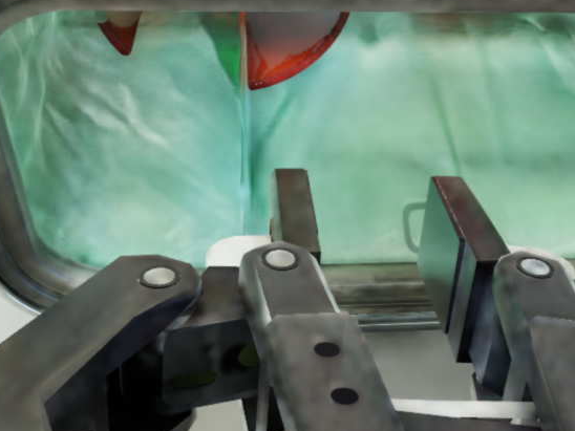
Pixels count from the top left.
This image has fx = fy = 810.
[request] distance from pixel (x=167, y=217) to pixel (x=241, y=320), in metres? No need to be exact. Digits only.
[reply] 0.14
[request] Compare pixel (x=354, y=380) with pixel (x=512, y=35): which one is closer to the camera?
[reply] pixel (x=354, y=380)
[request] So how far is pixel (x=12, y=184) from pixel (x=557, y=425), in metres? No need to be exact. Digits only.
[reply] 0.15
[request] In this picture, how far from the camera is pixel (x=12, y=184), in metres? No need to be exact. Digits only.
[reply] 0.20
